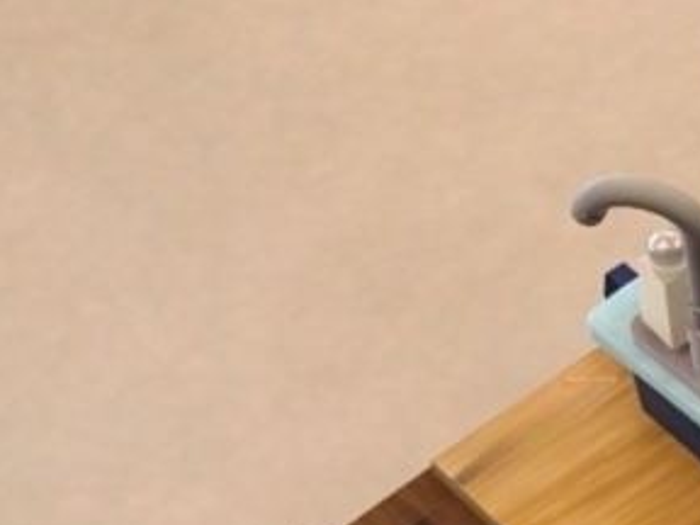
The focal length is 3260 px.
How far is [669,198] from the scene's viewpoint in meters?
1.883

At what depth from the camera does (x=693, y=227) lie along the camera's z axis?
74.30 inches

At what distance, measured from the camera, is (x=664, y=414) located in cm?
205.6

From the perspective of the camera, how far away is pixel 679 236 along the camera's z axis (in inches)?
76.97

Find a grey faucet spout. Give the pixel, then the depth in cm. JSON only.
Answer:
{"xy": [674, 207], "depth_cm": 188.3}
